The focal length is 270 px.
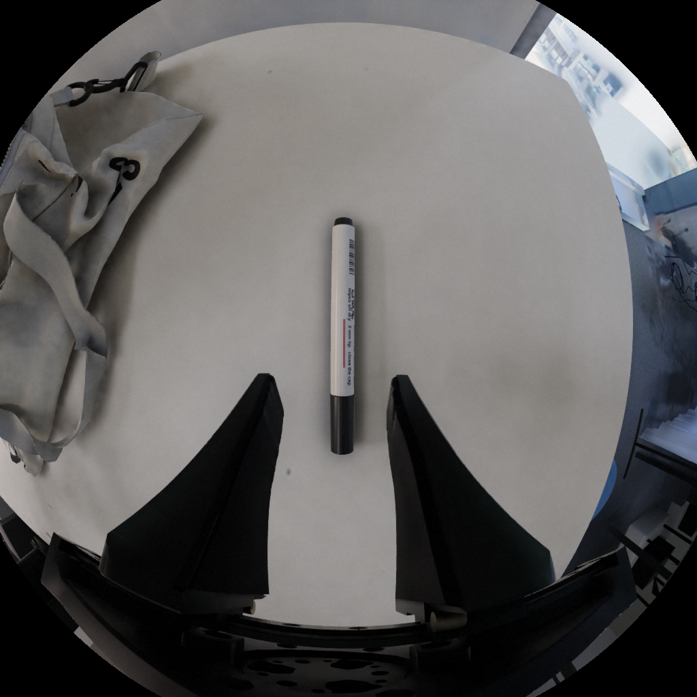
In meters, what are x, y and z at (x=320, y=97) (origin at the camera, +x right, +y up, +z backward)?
(-0.022, 0.196, -0.148)

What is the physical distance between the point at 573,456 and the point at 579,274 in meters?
0.155

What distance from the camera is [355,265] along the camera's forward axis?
0.158m

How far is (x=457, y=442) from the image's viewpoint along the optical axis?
166 mm

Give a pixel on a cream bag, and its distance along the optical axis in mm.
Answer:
(60,269), 109 mm

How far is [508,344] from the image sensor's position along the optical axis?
162 millimetres

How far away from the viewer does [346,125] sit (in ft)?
0.494

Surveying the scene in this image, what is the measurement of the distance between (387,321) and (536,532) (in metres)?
0.247

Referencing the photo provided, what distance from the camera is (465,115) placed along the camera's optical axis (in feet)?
0.490

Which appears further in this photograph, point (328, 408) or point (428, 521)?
point (328, 408)

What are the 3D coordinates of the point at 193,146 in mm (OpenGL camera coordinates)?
(-123, 161, -150)

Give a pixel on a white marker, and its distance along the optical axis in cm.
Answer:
[339,294], 14.6 cm

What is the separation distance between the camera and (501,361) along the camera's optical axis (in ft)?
0.532

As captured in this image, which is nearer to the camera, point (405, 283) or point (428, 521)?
point (428, 521)

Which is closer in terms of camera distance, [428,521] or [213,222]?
[428,521]

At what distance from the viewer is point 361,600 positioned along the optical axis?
177mm

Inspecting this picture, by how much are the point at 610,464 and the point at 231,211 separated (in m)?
0.410

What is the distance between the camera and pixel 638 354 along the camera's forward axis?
92.5cm

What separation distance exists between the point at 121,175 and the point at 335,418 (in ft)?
0.753
